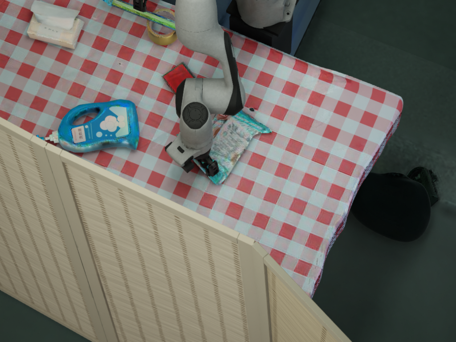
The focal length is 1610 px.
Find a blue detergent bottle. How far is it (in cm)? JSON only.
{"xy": [120, 120], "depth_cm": 452.0}
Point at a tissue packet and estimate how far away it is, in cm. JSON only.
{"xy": [73, 32], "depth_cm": 462.8}
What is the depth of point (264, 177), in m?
4.500
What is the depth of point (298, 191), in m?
4.484
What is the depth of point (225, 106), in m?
4.264
